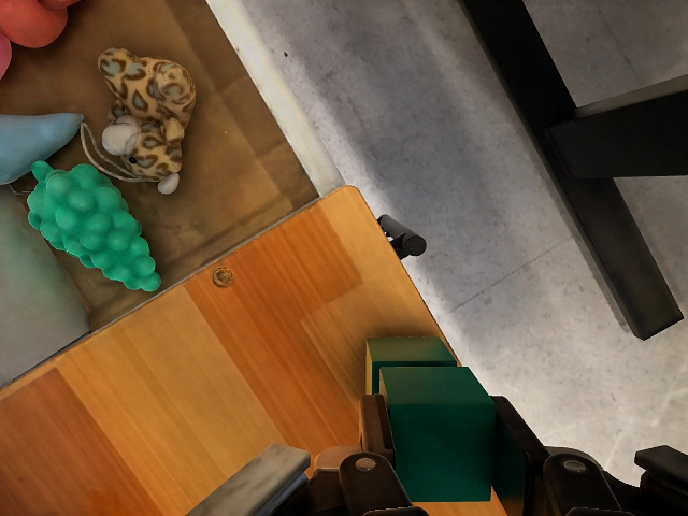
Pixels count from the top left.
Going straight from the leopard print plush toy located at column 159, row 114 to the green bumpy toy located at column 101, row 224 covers 0.06m.
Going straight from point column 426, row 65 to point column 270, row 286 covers 0.62m.
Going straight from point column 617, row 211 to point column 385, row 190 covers 0.33m.
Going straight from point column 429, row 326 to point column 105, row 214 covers 0.17m.
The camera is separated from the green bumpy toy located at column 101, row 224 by 0.26m.
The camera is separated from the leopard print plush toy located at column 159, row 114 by 0.26m.
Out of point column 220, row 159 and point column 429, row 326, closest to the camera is point column 429, row 326.
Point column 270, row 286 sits 0.21m from the camera.
